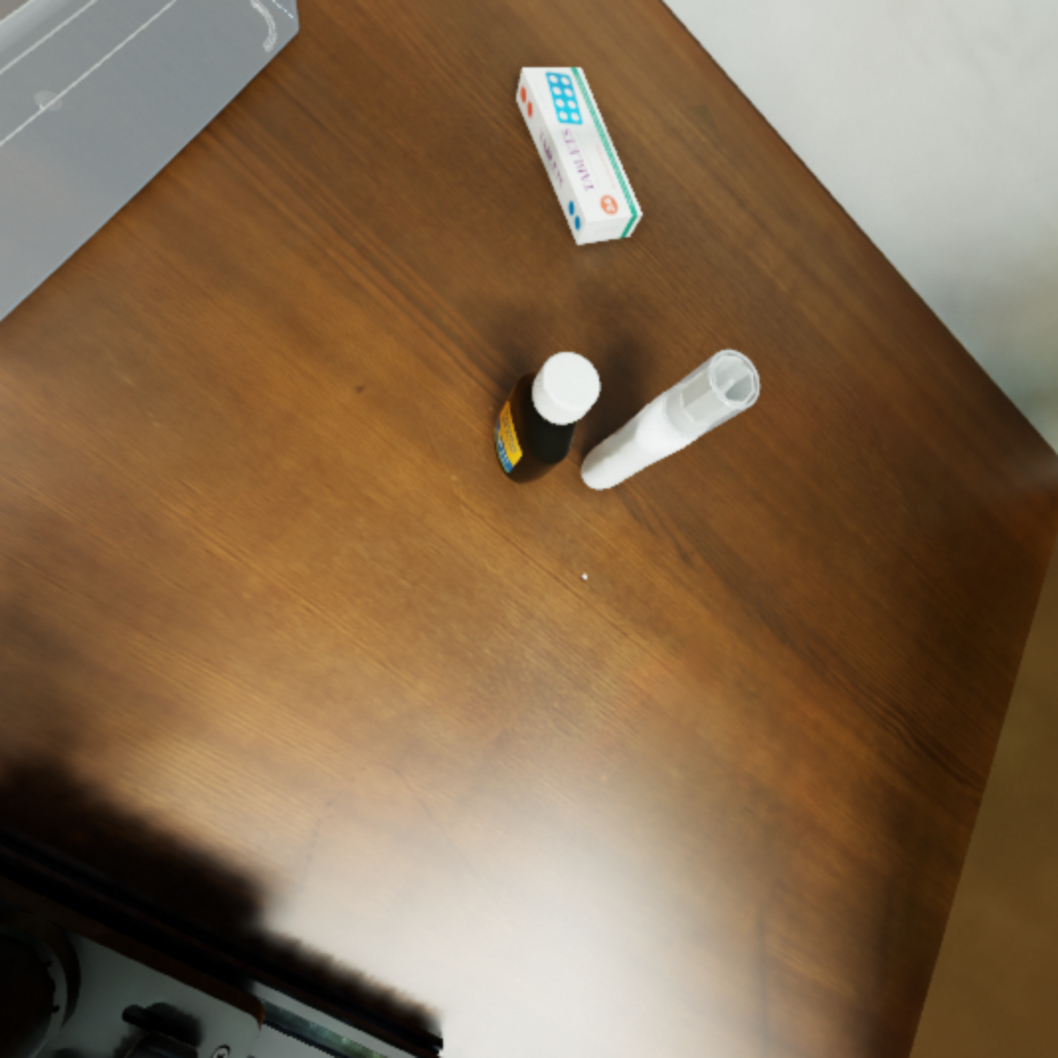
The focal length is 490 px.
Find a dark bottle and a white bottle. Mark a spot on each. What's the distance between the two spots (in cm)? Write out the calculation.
Dark bottle: at (517, 449), depth: about 28.5 cm
White bottle: at (627, 457), depth: about 28.3 cm
Offset in the image plane: about 6.5 cm
Depth offset = 28.5 - 28.3 = 0.2 cm
Distance = sqrt(offset in the image plane^2 + depth offset^2) = sqrt(6.5^2 + 0.2^2) = 6.5 cm
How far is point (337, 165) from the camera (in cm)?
31.8
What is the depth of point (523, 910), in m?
0.297
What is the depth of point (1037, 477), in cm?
55.6
